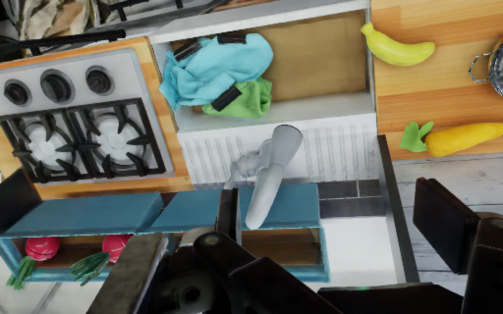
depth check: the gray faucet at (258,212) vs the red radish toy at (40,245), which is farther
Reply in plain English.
In terms of distance to the camera, between the gray faucet at (258,212) and the red radish toy at (40,245) the larger belongs to the red radish toy.

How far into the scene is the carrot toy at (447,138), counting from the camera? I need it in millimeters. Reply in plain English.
In this image, the depth of the carrot toy at (447,138) is roughly 533 millimeters.

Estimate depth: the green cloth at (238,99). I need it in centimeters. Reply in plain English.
Along the camera's viewing axis, the green cloth at (238,99) is 61.5 centimeters out.

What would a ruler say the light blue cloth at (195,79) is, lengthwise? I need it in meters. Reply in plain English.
Based on the photo, the length of the light blue cloth at (195,79) is estimated at 0.190 meters.

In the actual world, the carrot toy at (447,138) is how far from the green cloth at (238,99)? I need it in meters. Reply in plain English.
The 3D distance between the carrot toy at (447,138) and the green cloth at (238,99) comes to 0.312 meters.

